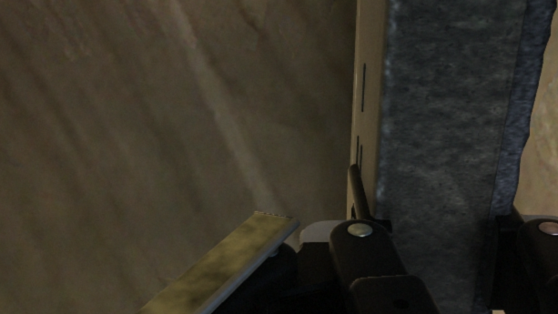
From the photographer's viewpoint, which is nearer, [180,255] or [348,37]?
[348,37]

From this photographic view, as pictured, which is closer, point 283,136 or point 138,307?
point 283,136

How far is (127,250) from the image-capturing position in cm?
22.6

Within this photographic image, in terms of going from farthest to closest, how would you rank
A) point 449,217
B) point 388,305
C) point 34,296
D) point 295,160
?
point 34,296 > point 295,160 > point 449,217 > point 388,305

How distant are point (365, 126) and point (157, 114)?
78 millimetres

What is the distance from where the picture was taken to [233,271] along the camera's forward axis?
0.354 ft

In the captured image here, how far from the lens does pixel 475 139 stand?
0.416 feet

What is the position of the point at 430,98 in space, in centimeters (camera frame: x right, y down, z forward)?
(2.8, -1.1, 12.2)

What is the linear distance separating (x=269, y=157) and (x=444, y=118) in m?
0.090

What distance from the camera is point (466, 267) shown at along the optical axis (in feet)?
0.471

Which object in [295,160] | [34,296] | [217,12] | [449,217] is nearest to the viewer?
[449,217]

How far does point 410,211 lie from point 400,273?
27 mm

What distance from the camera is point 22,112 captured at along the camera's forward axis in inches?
7.86

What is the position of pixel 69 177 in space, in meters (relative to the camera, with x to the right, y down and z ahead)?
(-0.068, 0.007, 0.211)

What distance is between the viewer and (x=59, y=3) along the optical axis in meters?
0.183

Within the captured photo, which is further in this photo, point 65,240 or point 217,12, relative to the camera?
point 65,240

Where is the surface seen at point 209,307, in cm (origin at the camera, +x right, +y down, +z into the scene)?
(-1.1, 2.3, 10.0)

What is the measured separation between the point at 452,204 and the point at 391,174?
0.015 m

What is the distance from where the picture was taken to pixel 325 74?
0.193 meters

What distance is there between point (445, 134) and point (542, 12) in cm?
2.8

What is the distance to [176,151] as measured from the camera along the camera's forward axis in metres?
0.206

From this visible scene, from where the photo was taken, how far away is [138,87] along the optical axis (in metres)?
0.196
